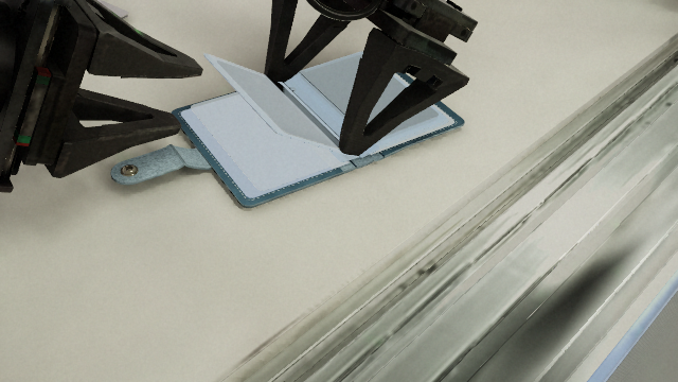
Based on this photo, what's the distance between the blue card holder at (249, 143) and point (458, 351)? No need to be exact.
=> about 18 centimetres
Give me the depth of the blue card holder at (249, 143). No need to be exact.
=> about 44 centimetres
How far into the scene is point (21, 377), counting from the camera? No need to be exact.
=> about 32 centimetres
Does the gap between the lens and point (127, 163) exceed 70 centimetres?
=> no
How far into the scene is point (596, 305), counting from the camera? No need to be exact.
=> about 35 centimetres
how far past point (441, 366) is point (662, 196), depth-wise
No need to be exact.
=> about 9 centimetres
